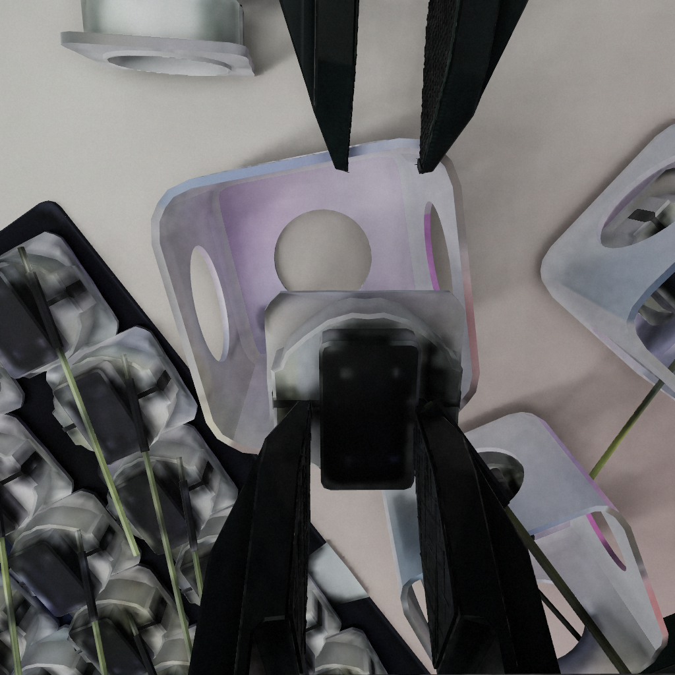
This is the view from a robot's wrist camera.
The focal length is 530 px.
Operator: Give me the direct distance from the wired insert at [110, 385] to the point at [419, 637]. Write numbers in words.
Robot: Fifteen centimetres
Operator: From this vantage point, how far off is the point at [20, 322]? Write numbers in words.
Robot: Nineteen centimetres
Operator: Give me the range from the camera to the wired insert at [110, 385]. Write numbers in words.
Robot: Twenty centimetres
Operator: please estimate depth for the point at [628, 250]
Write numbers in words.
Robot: Sixteen centimetres
